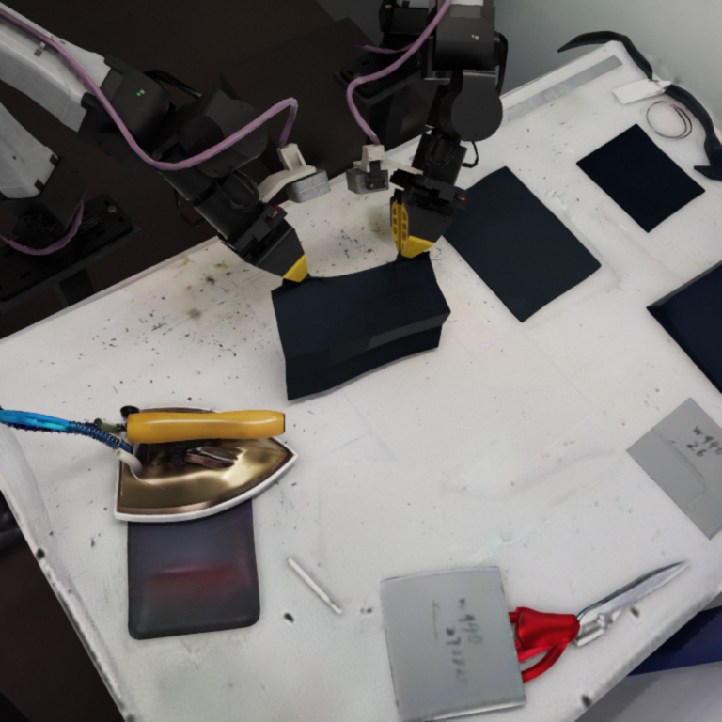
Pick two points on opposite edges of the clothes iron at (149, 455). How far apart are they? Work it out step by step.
Real size: about 14.0 cm
Edges: (149, 407), (149, 521)
Apparent size = 521 - 407 = 114 px
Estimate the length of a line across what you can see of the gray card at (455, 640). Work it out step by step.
Real size: about 14.2 cm
Edges: (388, 652), (512, 631)
Apparent size = sqrt((512 - 388)^2 + (652 - 631)^2) = 126 px
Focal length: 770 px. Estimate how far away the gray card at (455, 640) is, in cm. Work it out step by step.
Depth = focal length * real size / apparent size = 770 * 14.2 / 126 = 86.8 cm
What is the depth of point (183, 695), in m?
0.811
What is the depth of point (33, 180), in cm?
87.0
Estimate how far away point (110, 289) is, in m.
1.013
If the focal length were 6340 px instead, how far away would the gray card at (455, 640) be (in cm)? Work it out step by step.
Depth = focal length * real size / apparent size = 6340 * 14.2 / 126 = 714.5 cm
